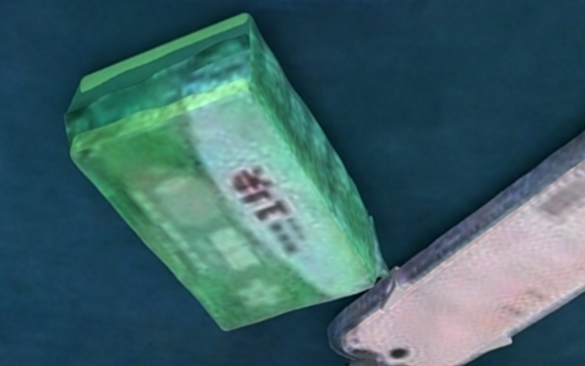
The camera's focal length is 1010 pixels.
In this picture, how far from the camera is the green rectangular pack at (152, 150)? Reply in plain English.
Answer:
The green rectangular pack at (152, 150) lies at roughly 0.325 metres from the camera.
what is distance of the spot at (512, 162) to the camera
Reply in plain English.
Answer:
The spot at (512, 162) appears at a camera distance of 0.394 metres.
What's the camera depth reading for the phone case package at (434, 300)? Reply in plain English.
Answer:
The z-distance from the camera to the phone case package at (434, 300) is 0.429 metres.
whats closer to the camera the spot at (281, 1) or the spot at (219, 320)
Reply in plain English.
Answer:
Weighing the spot at (281, 1) against the spot at (219, 320) for camera distance, the nearer is the spot at (281, 1).
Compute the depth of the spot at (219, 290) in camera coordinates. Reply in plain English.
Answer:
The distance from the camera to the spot at (219, 290) comes out to 0.381 metres.
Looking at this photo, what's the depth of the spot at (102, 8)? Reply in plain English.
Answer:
The spot at (102, 8) appears at a camera distance of 0.333 metres.
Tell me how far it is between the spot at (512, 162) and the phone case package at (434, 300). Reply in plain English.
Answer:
The spot at (512, 162) and the phone case package at (434, 300) sit about 0.072 metres from each other.
